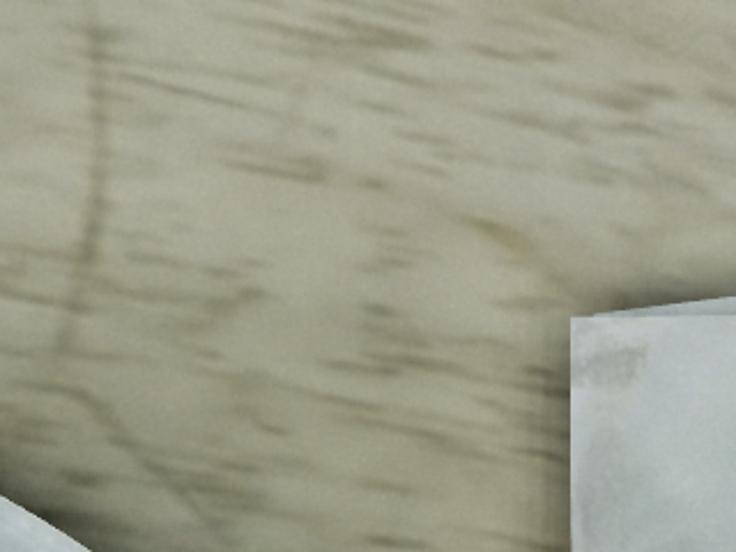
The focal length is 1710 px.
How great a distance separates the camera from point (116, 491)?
161 mm

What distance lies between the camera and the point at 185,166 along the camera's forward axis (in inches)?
6.18

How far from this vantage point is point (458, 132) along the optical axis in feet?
0.52

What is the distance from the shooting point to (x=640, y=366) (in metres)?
0.15

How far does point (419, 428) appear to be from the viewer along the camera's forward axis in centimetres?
16.1

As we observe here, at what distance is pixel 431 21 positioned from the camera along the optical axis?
156 millimetres

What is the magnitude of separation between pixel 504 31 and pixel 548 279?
23 millimetres

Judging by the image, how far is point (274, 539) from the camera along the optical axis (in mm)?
162

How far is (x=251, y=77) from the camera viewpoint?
0.512 ft

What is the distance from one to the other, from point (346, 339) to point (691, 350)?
32 millimetres

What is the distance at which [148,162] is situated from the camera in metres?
0.16

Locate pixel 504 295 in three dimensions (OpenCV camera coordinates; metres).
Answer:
(0.013, 0.002, 0.160)

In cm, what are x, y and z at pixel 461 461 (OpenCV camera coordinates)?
(0.9, 1.8, 16.2)

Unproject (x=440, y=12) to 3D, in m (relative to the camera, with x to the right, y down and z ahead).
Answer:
(0.006, -0.024, 0.156)
